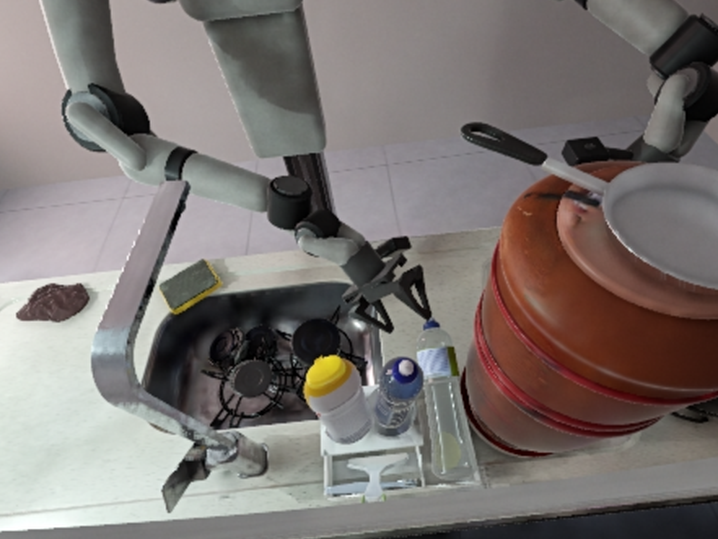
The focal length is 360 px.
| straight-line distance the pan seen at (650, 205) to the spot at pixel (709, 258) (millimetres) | 53 |
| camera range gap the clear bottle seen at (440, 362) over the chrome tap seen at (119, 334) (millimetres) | 229 |
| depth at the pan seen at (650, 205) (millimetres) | 262 |
